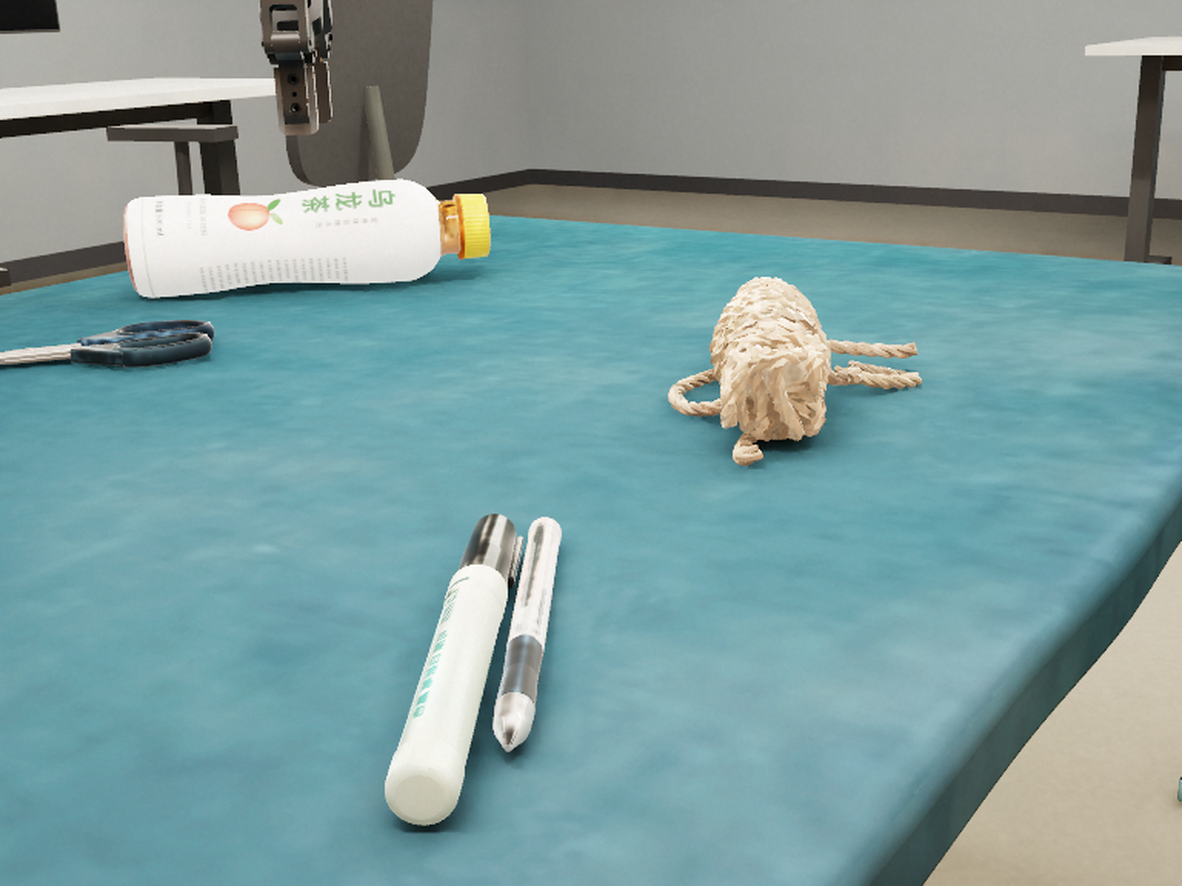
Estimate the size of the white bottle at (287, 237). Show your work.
True span ≈ 20.3 cm
Edges: (124, 248), (464, 226)
Span in the image = √((464 − 124)² + (248 − 226)²) = 341 px
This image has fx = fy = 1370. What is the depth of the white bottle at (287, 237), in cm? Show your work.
Distance = focal length × true span / span in the image = 1370 × 20.3 / 341 = 81.6 cm
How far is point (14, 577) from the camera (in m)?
0.419
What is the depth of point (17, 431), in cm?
57.2
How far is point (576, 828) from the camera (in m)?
0.281
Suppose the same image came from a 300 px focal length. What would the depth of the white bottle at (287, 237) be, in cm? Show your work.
Distance = focal length × true span / span in the image = 300 × 20.3 / 341 = 17.9 cm
